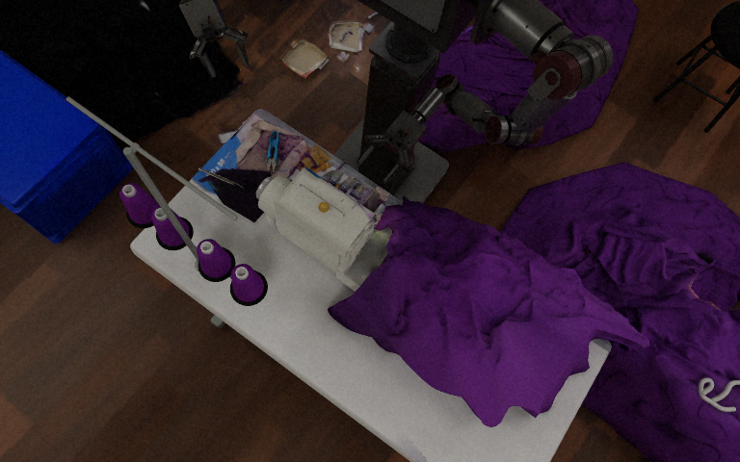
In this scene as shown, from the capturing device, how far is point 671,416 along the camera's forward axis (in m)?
1.835

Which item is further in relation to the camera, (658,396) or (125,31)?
(125,31)

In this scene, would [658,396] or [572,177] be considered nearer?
[658,396]

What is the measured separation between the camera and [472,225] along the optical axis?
63.10 inches

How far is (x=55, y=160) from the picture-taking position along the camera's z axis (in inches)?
79.30

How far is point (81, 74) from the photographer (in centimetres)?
225.6

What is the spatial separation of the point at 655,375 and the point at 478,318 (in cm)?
82.0

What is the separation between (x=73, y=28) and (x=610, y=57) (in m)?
2.093

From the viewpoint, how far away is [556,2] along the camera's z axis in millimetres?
2716

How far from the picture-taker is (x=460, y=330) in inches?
54.49

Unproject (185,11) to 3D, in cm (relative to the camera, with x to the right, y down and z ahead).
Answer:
(-44.1, -52.6, 139.2)

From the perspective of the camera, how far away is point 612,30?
2688 millimetres

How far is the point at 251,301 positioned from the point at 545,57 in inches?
32.54

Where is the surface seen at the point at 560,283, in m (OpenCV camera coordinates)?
(0.487, 0.134, 1.491)

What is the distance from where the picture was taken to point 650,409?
74.11 inches

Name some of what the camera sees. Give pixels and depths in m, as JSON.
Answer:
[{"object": "white overlock sewing machine", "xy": [351, 228], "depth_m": 1.332}, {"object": "dark purple cloth", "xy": [230, 192], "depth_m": 1.586}, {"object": "purple fabric garment", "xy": [524, 341], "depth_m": 1.349}, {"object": "stool", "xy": [726, 29], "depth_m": 2.288}, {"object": "purple thread cone", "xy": [242, 277], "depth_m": 1.218}]

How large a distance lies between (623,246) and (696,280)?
261mm

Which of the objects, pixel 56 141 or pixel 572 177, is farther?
pixel 572 177
